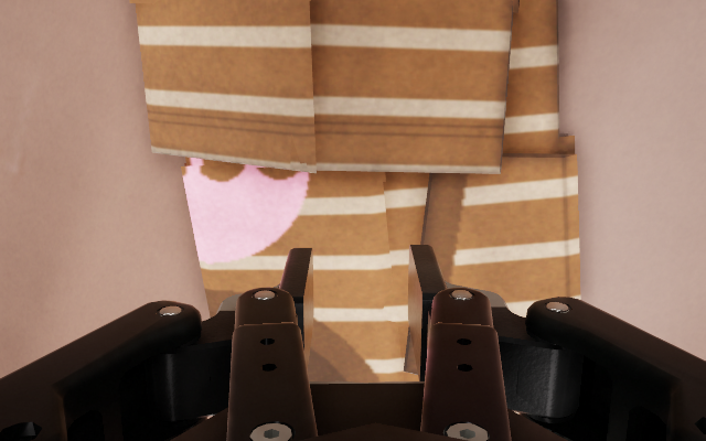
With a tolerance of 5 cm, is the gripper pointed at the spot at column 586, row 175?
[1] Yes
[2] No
2
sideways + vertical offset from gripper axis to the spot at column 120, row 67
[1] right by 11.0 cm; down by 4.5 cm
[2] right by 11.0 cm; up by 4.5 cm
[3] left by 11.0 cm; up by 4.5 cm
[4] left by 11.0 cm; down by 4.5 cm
3
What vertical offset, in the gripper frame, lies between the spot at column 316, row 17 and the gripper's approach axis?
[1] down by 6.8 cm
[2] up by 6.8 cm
2
